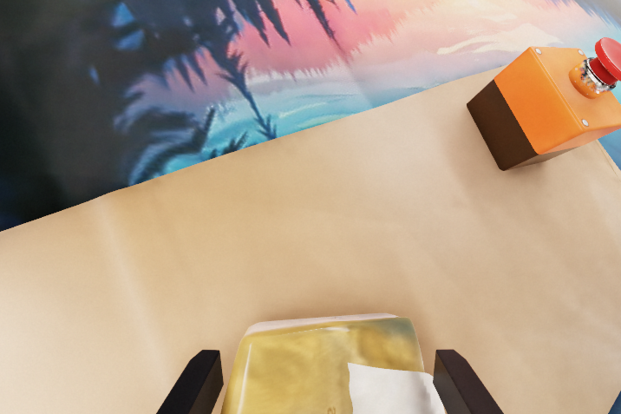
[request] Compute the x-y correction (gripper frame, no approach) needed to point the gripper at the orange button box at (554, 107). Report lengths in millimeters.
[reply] 164 right, 117 up
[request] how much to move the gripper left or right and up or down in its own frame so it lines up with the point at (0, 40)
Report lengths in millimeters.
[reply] 207 left, 153 up
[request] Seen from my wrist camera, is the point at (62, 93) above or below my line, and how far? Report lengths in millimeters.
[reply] 121 up
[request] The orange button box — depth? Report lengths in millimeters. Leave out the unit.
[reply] 172
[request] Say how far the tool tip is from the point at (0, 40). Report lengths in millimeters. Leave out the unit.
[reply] 271
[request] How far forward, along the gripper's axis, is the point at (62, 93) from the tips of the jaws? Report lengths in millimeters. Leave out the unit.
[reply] 84
